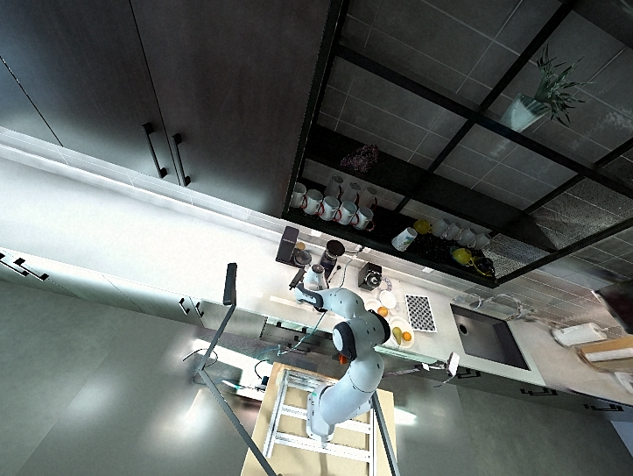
Find the distance between the cup located at [407, 235] and the point at [334, 16]. Give it in centimetres. Reply in plain English.
Somewhere around 82.5 cm.
Identify whichever of the cup located at [407, 235] and the cupboard door located at [172, 301] lies farther from the camera. Reply in plain English.
Probably the cupboard door.
Give the depth of the point at [325, 324] relative to the camera. Give it in centimetres. Reply in plain English.
Approximately 133.9 cm.
Is the point at [317, 253] farther from the camera than the point at [325, 404], or is it the other way around? Reply in plain English.
It would be the point at [317, 253].
Estimate depth: the point at [390, 417]. Give it in centimetres. Reply in plain English.
Somewhere near 109.0 cm.
Range to the point at [334, 16] (centimetres)? Reply in plain English.
About 47.2 cm.
what's the real distance the point at [210, 205] to the cupboard door located at [172, 301]
Give it in centimetres. Reply in plain English.
That's roughly 70.8 cm.
